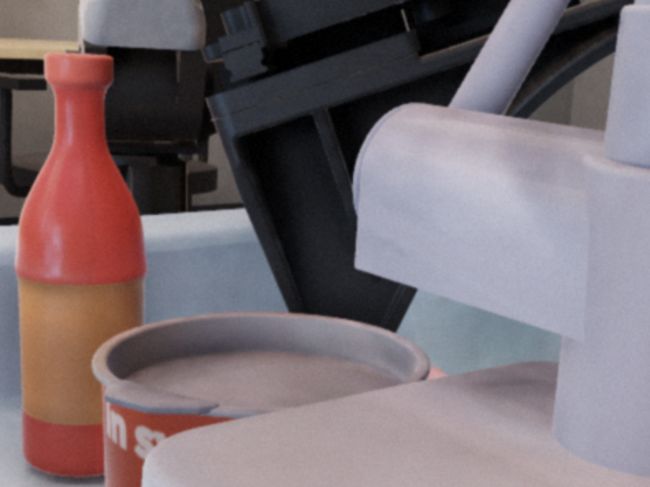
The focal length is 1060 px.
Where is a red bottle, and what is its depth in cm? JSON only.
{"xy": [81, 223], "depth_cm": 26.4}
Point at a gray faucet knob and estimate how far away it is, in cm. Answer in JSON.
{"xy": [511, 33], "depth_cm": 17.6}
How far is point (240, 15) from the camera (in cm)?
24.4
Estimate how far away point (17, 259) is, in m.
0.273
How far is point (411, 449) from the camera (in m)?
0.141
